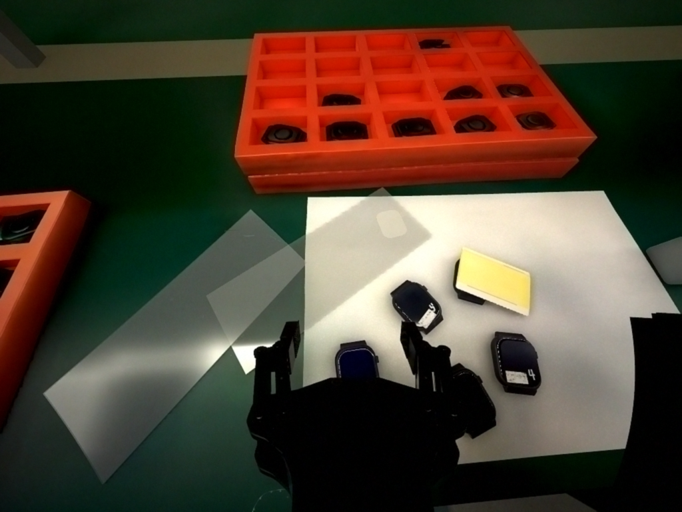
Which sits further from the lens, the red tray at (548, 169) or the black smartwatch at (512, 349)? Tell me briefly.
The red tray sits farther back.
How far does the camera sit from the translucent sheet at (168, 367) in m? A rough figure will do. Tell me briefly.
Its depth is about 0.24 metres.
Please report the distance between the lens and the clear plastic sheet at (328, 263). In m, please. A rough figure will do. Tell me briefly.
About 0.28 metres.
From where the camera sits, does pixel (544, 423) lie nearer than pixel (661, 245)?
Yes
